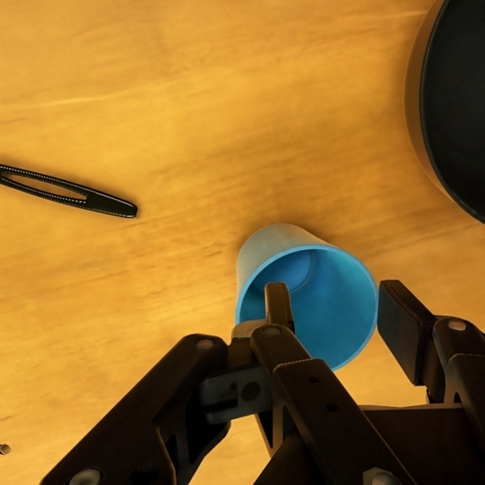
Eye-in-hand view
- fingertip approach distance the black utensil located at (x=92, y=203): 4.7 inches
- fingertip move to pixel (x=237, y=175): Left: 1.4 inches, up: 1.2 inches, forward: 5.3 inches
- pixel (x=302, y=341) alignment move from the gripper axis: Right: 0.1 inches, down: 2.5 inches
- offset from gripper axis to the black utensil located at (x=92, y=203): Left: 5.1 inches, up: 0.6 inches
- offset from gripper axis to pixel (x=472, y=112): Right: 4.7 inches, up: 2.7 inches
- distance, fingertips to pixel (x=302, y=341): 4.1 inches
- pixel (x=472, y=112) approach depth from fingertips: 5.9 inches
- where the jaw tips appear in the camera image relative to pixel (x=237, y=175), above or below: Below
